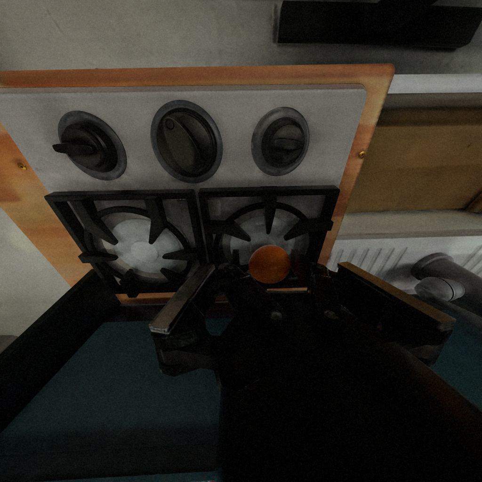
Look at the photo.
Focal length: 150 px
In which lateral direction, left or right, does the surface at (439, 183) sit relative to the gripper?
Right.
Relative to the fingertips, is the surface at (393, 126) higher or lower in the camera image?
The surface at (393, 126) is higher in the camera image.
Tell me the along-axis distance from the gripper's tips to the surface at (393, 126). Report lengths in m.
About 0.087 m.
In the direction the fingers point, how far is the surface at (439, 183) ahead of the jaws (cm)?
11.9 cm ahead.
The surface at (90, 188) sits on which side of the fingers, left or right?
Left, judging by the image.
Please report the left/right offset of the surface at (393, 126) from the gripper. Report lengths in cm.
Roughly 18.6 cm to the right for the surface at (393, 126).
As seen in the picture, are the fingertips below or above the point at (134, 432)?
The fingertips appear above the point at (134, 432) in the picture.
